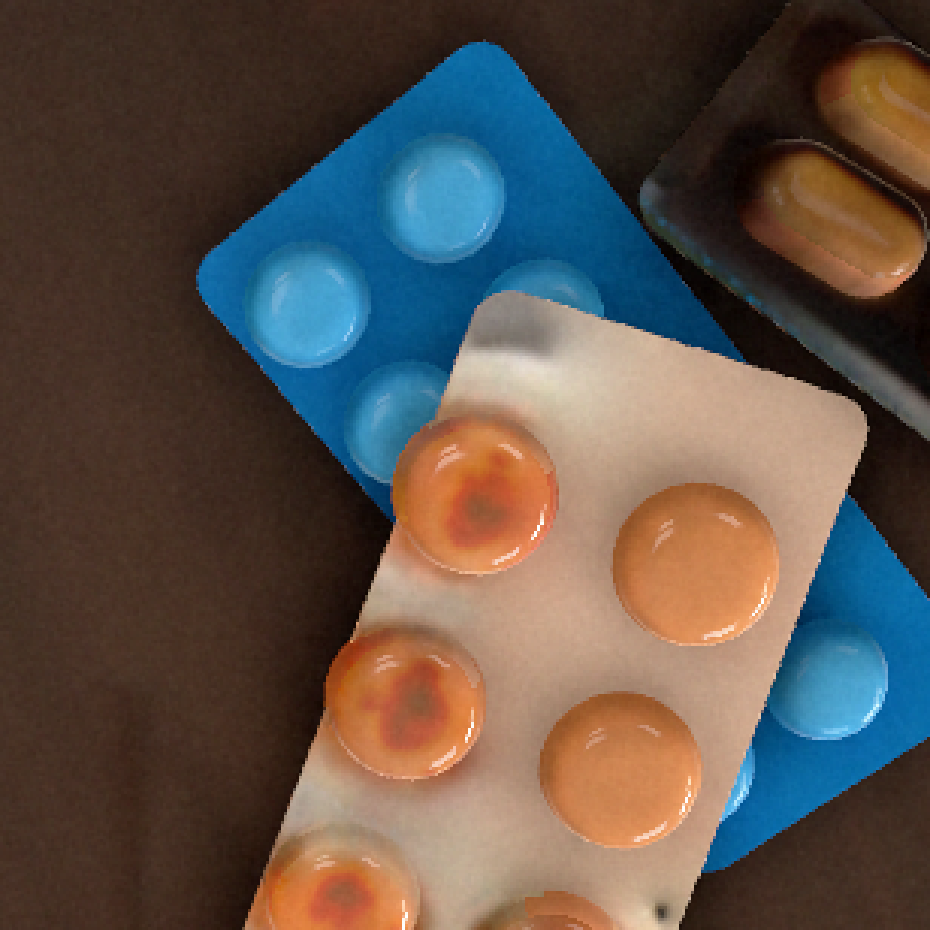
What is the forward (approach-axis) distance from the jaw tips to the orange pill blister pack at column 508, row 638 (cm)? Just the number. 6.6
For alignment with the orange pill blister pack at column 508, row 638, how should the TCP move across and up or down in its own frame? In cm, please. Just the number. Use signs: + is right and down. (+1.4, +4.3)
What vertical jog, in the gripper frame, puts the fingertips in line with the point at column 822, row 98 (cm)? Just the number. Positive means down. -1.2
